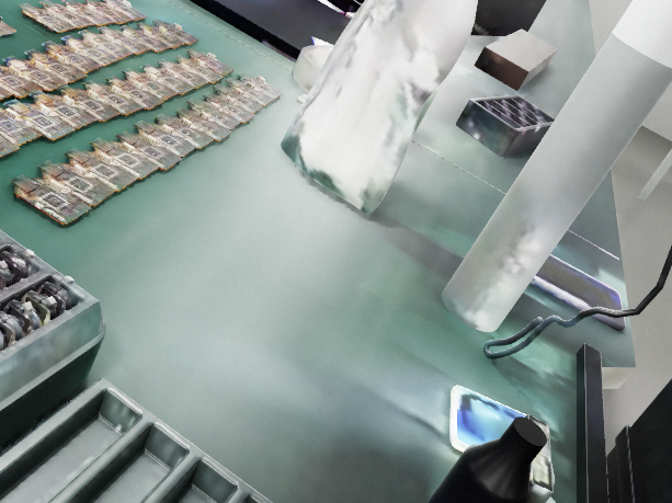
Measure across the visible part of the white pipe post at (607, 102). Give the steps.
Physical size ≈ 6.3 cm
Endpoints: (578, 83), (641, 124)
Size in pixels = √((641 − 578)² + (124 − 83)²) = 75 px
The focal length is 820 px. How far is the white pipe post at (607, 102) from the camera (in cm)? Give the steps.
Depth = focal length × physical size ÷ size in pixels = 820 × 6.3 ÷ 75 = 68.9 cm
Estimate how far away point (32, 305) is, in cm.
49.6
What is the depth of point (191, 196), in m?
0.776
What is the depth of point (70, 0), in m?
1.045
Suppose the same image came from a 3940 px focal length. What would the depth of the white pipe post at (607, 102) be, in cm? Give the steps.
Depth = focal length × physical size ÷ size in pixels = 3940 × 6.3 ÷ 75 = 331.0 cm
